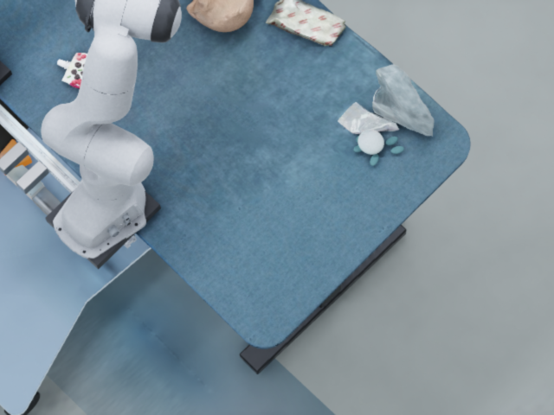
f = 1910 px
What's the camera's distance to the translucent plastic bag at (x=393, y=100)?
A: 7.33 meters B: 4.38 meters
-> B
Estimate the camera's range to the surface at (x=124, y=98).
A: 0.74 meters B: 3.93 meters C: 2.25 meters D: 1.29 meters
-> B
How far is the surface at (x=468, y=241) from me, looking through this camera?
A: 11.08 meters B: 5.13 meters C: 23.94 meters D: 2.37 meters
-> B
